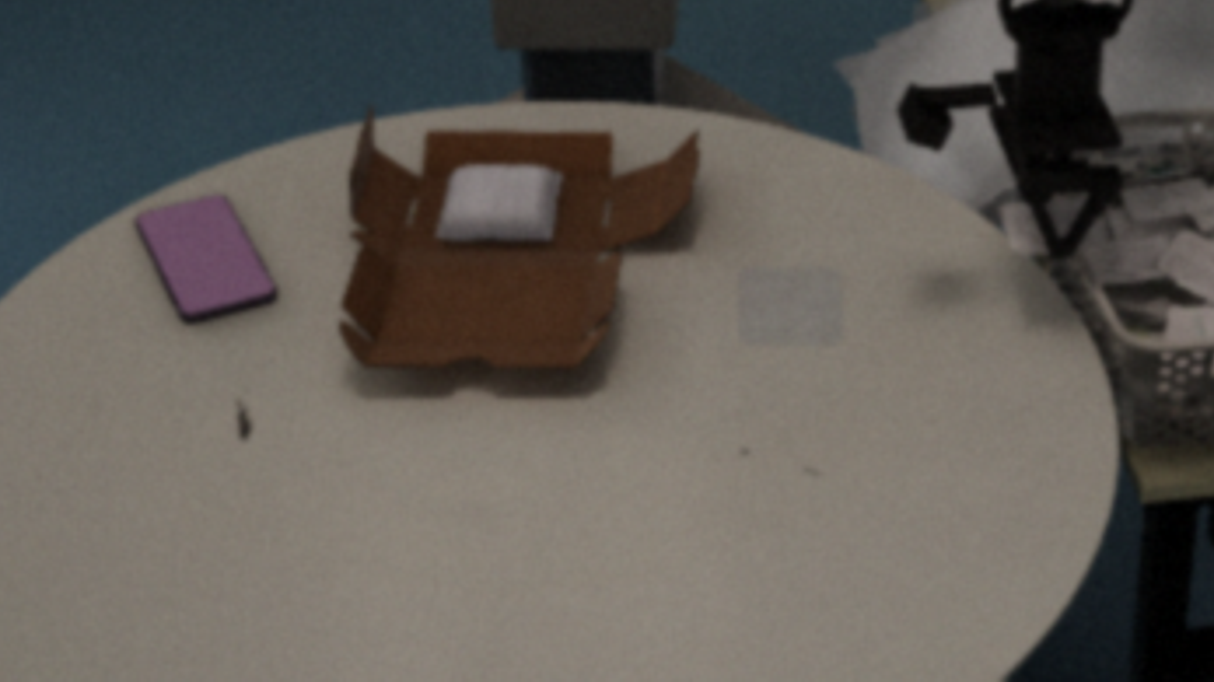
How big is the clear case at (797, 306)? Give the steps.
Physical size ≈ 7.2 cm
Edge pixels: (738, 306), (842, 306)
Size in pixels = 842 − 738 = 104 px
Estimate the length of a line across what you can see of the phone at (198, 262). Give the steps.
Physical size ≈ 7.4 cm
Edge pixels: (161, 281), (248, 237)
Size in pixels = √((248 − 161)² + (281 − 237)²) = 97 px
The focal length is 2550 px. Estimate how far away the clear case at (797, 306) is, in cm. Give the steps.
Distance = focal length × physical size / size in pixels = 2550 × 7.2 / 104 = 176.5 cm
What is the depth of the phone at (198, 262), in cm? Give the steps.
Distance = focal length × physical size / size in pixels = 2550 × 7.4 / 97 = 194.5 cm
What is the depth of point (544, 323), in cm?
174.7
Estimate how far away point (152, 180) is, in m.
3.483
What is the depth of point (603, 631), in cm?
151.3
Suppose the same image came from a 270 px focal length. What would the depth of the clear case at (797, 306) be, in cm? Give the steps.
Distance = focal length × physical size / size in pixels = 270 × 7.2 / 104 = 18.7 cm
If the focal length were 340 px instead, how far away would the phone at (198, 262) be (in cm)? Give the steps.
Distance = focal length × physical size / size in pixels = 340 × 7.4 / 97 = 25.9 cm
